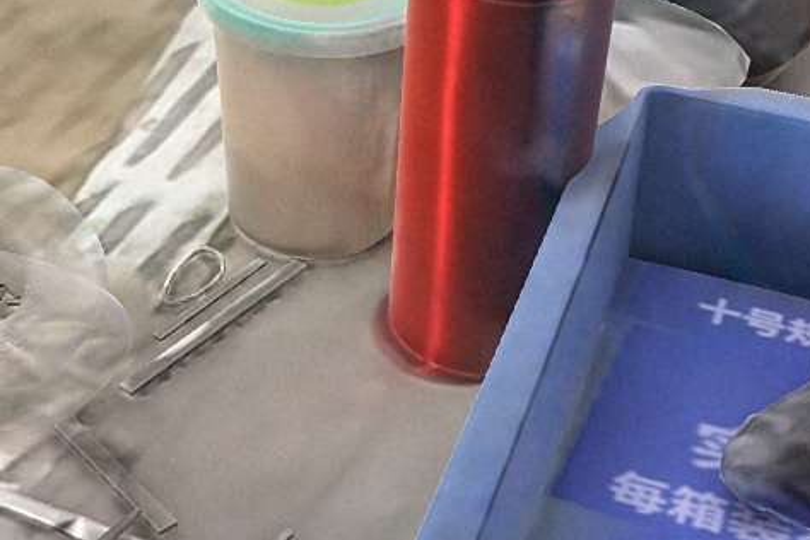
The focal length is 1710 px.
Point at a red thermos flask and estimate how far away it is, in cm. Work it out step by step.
Position in the image: (484, 137)
Edge pixels: (398, 154), (575, 175)
Size in pixels = sqrt((575 - 398)^2 + (175 - 154)^2) = 178 px
Real size: about 5.8 cm
Depth = focal length * real size / size in pixels = 1710 * 5.8 / 178 = 55.7 cm
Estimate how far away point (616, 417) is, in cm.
54.8
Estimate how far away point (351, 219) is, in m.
0.607
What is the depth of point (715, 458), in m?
0.537
